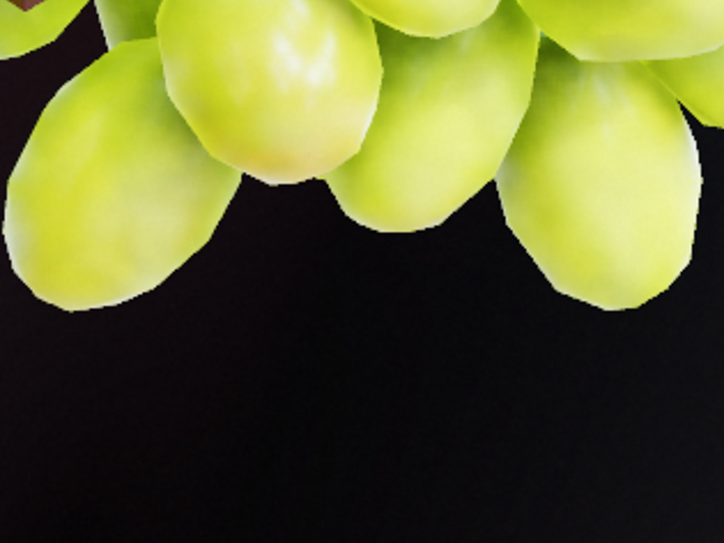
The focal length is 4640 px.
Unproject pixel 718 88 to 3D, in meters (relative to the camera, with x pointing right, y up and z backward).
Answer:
(0.035, 0.018, -0.462)

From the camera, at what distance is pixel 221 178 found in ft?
1.50

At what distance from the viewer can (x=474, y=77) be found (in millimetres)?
452

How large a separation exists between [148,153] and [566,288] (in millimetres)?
49

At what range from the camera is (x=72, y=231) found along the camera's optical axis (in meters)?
0.46

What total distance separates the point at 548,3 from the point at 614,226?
2.9 centimetres

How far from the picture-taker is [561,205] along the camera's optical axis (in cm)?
46.5

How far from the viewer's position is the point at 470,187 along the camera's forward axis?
0.46m

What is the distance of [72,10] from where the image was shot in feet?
1.51

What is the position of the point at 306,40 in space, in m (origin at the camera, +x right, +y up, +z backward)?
(-0.005, 0.022, -0.436)

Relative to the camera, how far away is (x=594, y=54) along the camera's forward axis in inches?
17.68

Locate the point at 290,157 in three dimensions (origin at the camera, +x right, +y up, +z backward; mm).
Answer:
(-7, 11, -436)

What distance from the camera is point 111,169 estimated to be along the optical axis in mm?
454

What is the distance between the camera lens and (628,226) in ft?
1.53

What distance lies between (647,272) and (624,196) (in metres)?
0.01
